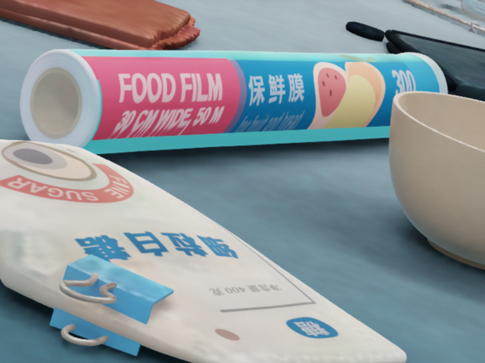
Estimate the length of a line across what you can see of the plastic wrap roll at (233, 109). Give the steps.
Physical size ≈ 4.8 cm
Endpoints: (233, 50), (233, 145)
Size in the image = 145 - 50 = 95 px
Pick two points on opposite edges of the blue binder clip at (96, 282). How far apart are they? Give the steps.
Physical size ≈ 3.2 cm
Endpoints: (66, 269), (152, 306)
Size in the image = √((152 - 66)² + (306 - 269)²) = 94 px
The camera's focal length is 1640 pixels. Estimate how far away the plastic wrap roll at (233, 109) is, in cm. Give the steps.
Depth = focal length · physical size / size in the image = 1640 · 4.8 / 95 = 82.9 cm
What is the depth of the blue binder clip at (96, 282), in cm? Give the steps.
Depth = focal length · physical size / size in the image = 1640 · 3.2 / 94 = 55.8 cm
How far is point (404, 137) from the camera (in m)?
0.741
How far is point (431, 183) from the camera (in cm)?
73.1
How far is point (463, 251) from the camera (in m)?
0.746
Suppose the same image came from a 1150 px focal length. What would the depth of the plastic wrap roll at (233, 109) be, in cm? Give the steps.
Depth = focal length · physical size / size in the image = 1150 · 4.8 / 95 = 58.1 cm
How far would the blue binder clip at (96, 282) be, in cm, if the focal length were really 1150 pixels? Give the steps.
Depth = focal length · physical size / size in the image = 1150 · 3.2 / 94 = 39.1 cm
